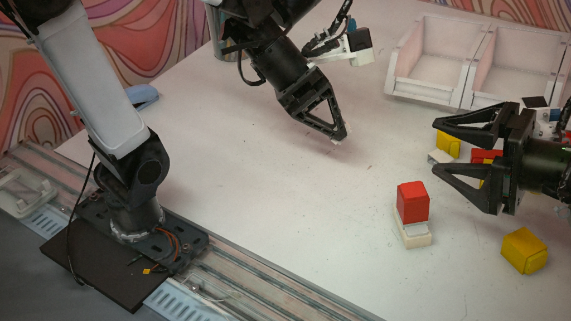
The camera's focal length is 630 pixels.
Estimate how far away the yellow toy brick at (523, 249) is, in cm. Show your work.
Physical size ≈ 5.5 cm
Edge pixels: (507, 234), (542, 267)
Size in pixels = √((542 − 507)² + (267 − 234)²) = 48 px
Distance from the camera = focal length × physical size / size in pixels = 630 × 5.5 / 48 = 72.2 cm
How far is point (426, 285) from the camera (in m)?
0.746
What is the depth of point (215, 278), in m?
0.786
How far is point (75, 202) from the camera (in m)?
0.916
